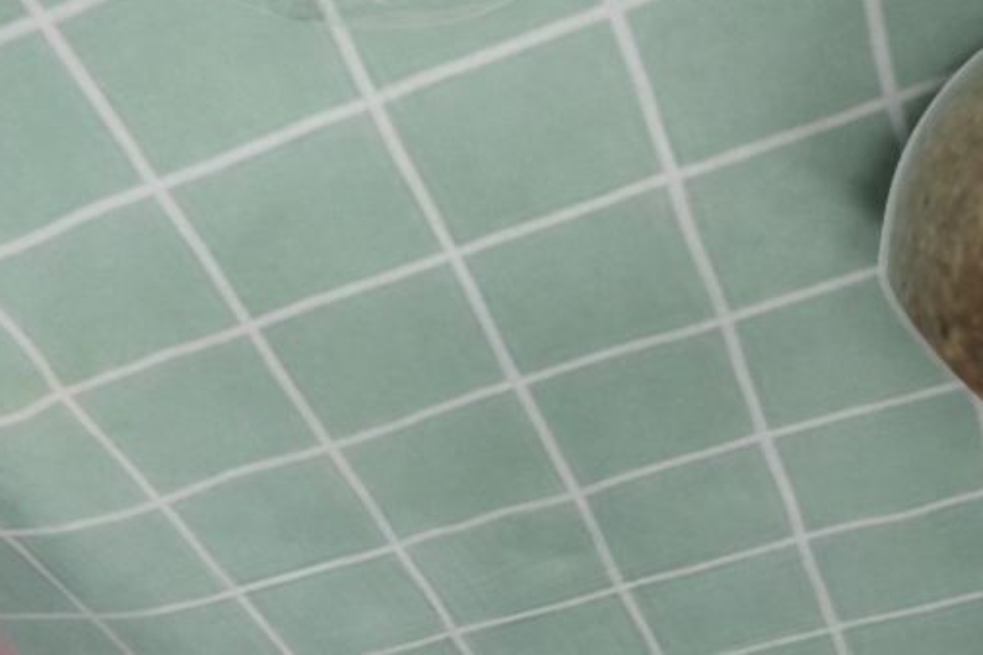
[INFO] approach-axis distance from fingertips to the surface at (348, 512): 0.152 meters
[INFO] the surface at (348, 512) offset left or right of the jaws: left 0.016 meters
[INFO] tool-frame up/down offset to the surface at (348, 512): down 0.140 meters
